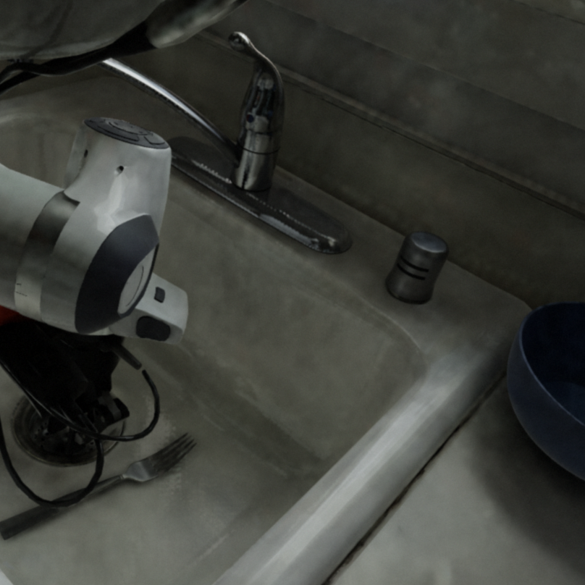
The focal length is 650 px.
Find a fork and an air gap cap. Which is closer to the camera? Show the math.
Fork: at (140, 474), depth ≈ 64.4 cm
Air gap cap: at (413, 251), depth ≈ 57.0 cm
Comparison: 57.0 < 64.4
Answer: air gap cap
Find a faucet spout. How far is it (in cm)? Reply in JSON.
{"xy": [142, 78], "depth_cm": 59.0}
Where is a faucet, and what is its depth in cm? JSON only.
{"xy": [263, 103], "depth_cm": 61.4}
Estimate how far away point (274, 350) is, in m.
0.672
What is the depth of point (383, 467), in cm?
43.8
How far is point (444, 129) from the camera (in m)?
0.660
